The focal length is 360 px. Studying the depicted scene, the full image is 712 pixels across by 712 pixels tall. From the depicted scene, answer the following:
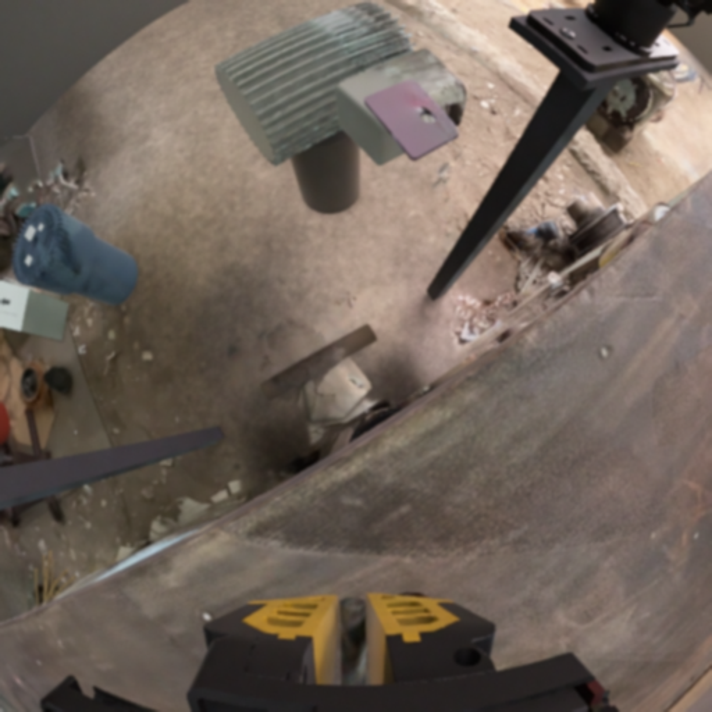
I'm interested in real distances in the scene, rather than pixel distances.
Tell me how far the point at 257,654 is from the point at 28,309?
1434 millimetres

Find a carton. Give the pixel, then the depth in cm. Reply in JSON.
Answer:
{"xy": [13, 305], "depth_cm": 88.4}

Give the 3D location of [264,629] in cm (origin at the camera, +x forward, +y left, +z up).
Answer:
(6.5, 2.1, -6.3)

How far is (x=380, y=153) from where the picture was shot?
0.520 m

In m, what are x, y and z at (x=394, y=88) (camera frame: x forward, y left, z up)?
(0.389, -0.051, 0.356)

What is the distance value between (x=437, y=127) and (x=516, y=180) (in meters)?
0.130

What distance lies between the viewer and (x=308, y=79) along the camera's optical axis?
0.532 m

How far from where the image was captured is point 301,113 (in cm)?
56.5

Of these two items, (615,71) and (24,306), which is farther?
(24,306)

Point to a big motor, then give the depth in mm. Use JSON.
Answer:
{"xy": [316, 57], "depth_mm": 503}

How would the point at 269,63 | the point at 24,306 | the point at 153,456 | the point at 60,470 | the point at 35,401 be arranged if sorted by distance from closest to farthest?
the point at 60,470, the point at 269,63, the point at 153,456, the point at 24,306, the point at 35,401

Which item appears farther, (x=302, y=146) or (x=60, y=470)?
(x=302, y=146)

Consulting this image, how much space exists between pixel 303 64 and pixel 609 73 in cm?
54.4

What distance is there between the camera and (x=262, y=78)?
507 mm

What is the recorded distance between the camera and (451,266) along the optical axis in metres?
0.789

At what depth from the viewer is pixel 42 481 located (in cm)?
33.7

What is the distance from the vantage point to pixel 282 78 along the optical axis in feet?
1.694

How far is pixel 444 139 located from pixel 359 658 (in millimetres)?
479

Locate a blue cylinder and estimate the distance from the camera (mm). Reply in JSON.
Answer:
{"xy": [75, 251], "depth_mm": 773}

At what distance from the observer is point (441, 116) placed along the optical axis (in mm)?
383
